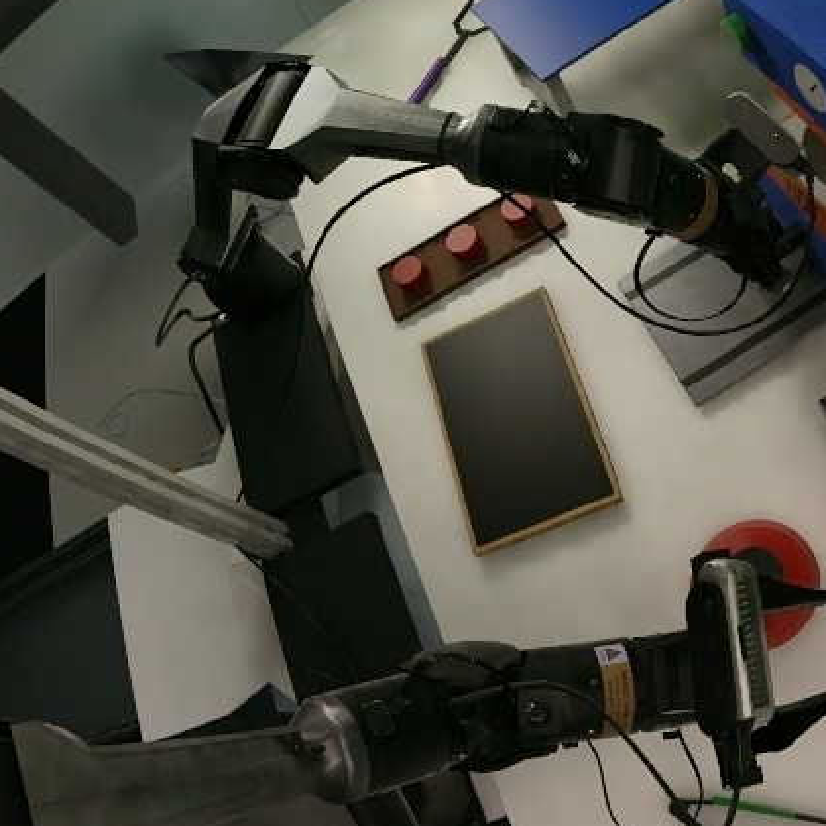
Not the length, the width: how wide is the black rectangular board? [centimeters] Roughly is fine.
14
